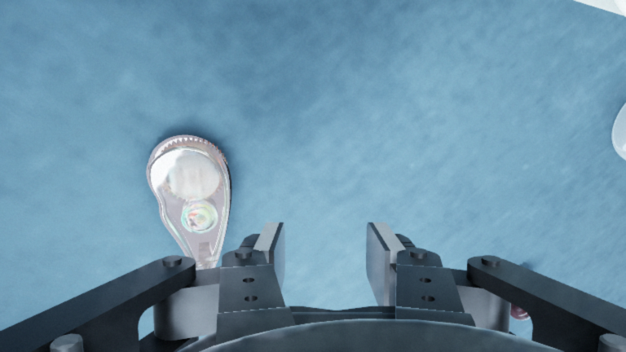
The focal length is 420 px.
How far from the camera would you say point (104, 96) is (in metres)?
0.199

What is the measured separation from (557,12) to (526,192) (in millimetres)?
115

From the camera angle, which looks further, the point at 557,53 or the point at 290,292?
the point at 290,292

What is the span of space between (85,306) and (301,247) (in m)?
0.184

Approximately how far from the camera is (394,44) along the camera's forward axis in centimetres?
21.4

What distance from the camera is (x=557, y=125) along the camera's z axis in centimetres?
25.9

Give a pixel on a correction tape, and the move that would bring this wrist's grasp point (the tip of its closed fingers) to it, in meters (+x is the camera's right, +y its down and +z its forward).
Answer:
[181, 182], offset (-0.072, -0.026, 0.054)

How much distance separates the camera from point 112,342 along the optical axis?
0.284 ft

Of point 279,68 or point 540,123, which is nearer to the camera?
point 279,68

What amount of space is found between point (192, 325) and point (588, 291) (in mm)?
357

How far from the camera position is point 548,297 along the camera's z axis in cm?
9.1

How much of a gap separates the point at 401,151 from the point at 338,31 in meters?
0.080

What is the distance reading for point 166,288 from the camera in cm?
10.1

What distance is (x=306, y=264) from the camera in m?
0.273

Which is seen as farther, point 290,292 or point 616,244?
point 616,244

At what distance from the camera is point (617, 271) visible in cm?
34.1

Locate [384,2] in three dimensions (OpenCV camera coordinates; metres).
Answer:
(0.035, -0.085, 0.203)

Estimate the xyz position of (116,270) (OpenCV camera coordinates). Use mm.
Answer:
(-116, 56, 247)
